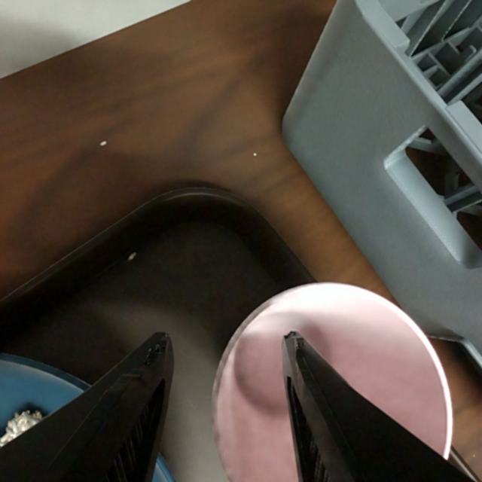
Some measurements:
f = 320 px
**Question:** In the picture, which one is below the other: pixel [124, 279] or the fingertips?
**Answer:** The fingertips.

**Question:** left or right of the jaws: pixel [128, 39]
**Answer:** left

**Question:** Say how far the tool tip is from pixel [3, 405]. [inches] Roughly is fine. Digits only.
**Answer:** 6

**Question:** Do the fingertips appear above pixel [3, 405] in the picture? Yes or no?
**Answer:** Yes.

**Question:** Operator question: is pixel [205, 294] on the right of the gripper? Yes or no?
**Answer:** No.

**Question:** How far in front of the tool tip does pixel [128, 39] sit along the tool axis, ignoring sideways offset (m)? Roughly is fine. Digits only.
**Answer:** 0.19

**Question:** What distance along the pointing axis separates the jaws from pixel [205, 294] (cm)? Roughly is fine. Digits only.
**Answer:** 8

